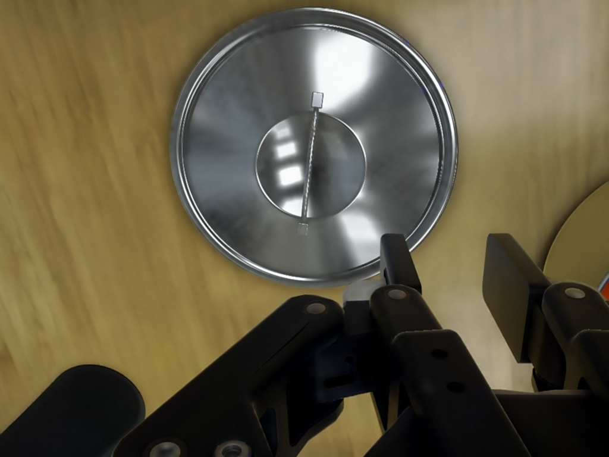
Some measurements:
> Tell me which of the spot at (123, 16) and the spot at (476, 432) is more distant from the lens. Use a full sentence.
Depth comparison of the spot at (123, 16) and the spot at (476, 432): the farther is the spot at (123, 16).
> If I'm looking through this camera, how far away is the silver lid at pixel (330, 86)? Round it. Use a full sentence.
The distance from the camera to the silver lid at pixel (330, 86) is 0.21 metres.
> What is the distance between the camera and the spot at (575, 40)? Round it. Use a full sentence.
Seen from the camera, the spot at (575, 40) lies at a depth of 0.21 metres.
